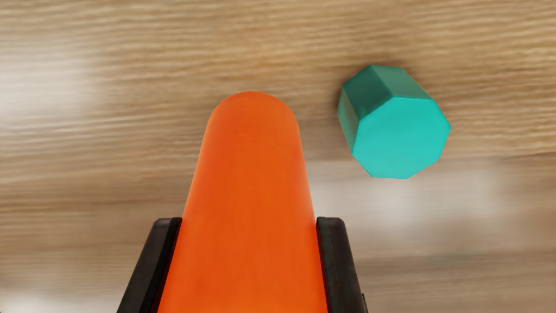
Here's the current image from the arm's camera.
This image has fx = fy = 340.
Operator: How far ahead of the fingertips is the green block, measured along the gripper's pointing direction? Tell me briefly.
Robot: The gripper's remaining advance to be level with the green block is 0.059 meters.
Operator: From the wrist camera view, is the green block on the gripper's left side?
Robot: No.
